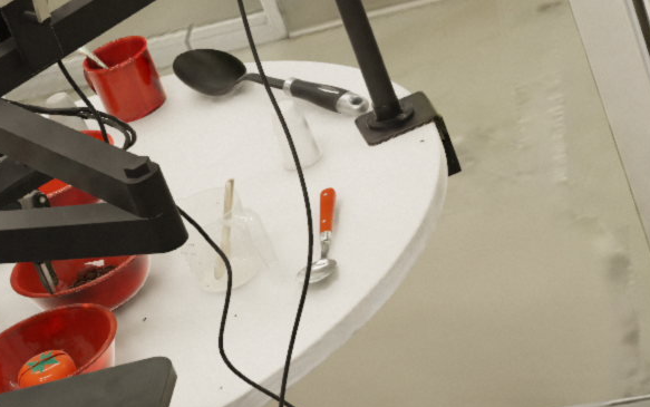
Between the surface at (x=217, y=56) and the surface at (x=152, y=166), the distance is 1.5 metres.
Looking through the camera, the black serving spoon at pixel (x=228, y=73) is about 2.7 metres away.
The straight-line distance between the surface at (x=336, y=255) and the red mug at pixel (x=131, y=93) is 0.6 metres.
